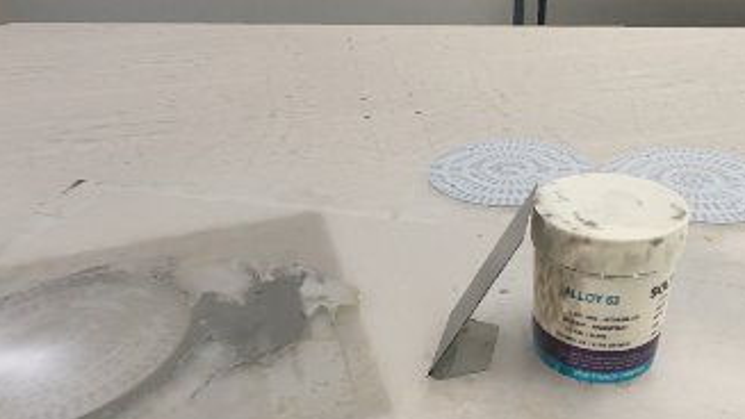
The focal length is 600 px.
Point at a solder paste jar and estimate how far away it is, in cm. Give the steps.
Location: (575, 322)
Edge pixels: (533, 310), (662, 325)
Apparent span = √((662 − 533)² + (325 − 310)²) = 130 px
Real span ≈ 5.4 cm
Distance = focal length × real span ÷ apparent span = 600 × 5.4 ÷ 130 = 24.9 cm
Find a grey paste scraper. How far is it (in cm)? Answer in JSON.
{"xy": [452, 358], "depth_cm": 27.6}
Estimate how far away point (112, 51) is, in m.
0.926
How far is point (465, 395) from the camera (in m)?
0.259
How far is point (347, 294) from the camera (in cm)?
32.4
